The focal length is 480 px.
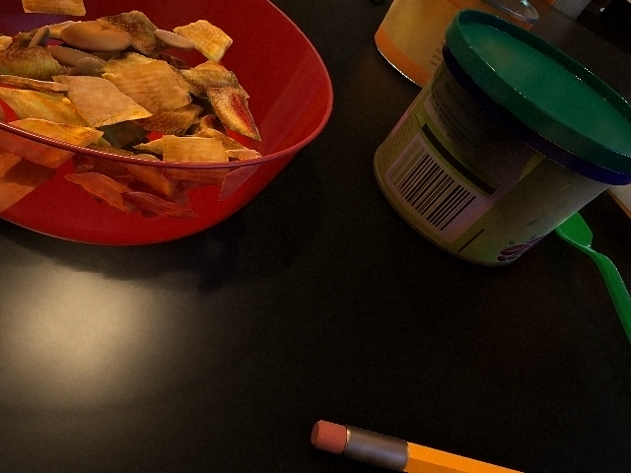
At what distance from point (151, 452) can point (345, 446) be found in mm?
44

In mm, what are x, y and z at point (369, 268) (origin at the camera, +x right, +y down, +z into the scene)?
(19, 11, 172)

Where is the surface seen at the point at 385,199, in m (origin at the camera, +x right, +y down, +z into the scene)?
(0.030, -0.016, 0.206)

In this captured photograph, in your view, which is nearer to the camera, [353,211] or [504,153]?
[504,153]

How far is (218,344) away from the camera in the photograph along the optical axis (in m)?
0.13

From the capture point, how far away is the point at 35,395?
0.329 feet

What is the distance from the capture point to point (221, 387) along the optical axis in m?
0.12

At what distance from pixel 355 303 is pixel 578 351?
0.334ft

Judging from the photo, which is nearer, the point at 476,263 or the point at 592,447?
the point at 592,447

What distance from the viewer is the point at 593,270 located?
0.24m

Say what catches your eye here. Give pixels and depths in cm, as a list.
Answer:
- flat square chip (109, 107): 13.2 cm
- pencil (412, 454): 12.0 cm
- green lid (496, 57): 17.4 cm

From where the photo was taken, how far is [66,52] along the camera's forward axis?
0.14 metres

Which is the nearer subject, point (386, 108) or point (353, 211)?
point (353, 211)

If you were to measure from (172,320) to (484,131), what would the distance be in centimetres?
11.8

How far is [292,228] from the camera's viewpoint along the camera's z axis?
168 millimetres

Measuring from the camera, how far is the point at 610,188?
0.917ft

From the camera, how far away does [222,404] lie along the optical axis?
0.381 ft

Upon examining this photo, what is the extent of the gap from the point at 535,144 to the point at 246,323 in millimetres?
107
